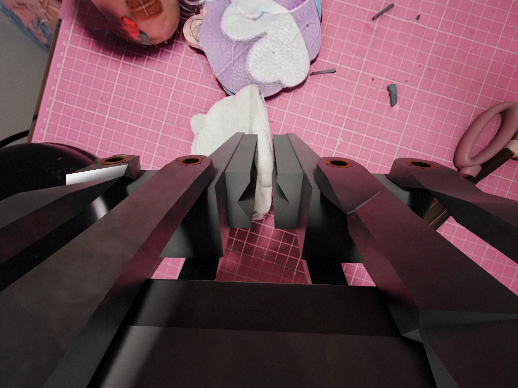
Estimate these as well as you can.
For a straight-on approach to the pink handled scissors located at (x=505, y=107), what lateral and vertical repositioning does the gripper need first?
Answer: 18.8 cm right; 2.0 cm up
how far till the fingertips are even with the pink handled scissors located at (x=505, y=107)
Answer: 6.3 cm
